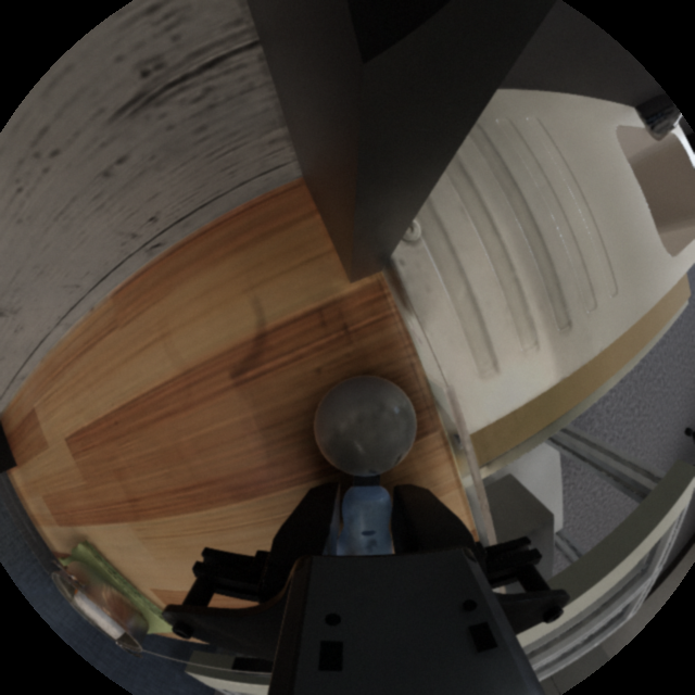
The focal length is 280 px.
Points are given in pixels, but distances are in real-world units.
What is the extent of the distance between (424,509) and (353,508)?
0.03m

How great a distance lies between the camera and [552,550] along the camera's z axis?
12.06 inches

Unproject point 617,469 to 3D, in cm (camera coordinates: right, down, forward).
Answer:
(38.2, 17.3, 23.9)

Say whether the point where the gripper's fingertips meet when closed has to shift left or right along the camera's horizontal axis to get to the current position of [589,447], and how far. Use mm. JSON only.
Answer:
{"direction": "right", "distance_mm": 384}

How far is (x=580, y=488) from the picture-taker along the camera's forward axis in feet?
2.20

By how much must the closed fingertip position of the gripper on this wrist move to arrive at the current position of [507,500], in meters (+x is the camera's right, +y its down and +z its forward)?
(0.276, 0.207, 0.292)

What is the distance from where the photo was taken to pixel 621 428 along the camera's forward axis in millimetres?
653

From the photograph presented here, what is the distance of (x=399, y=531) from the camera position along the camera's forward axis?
0.08 m

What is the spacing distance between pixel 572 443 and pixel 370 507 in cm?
47.2

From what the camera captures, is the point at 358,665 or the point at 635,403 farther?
the point at 635,403

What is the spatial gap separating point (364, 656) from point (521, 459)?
23.20 inches

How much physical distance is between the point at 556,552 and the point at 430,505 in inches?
50.73

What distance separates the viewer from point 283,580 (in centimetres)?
4.8

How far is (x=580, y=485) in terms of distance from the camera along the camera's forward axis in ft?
2.19

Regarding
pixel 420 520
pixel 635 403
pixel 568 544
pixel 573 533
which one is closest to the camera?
pixel 420 520

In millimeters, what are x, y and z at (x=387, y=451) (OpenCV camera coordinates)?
(12, 32, 82)

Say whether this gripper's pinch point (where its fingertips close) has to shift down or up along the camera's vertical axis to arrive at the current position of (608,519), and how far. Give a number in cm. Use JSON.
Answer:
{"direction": "down", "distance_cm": 70.7}

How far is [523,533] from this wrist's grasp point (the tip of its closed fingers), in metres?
0.40

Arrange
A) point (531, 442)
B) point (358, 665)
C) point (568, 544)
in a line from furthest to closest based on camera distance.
point (568, 544)
point (531, 442)
point (358, 665)

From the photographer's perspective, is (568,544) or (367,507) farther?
(568,544)

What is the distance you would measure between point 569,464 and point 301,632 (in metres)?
1.03

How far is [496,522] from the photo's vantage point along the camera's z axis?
0.35 m

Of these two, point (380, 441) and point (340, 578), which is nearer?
point (340, 578)

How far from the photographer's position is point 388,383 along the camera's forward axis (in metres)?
0.09

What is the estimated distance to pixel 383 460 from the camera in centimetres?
8.3

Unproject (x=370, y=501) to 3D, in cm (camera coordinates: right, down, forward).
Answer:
(0.8, 5.3, 8.6)

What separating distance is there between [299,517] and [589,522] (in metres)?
1.36
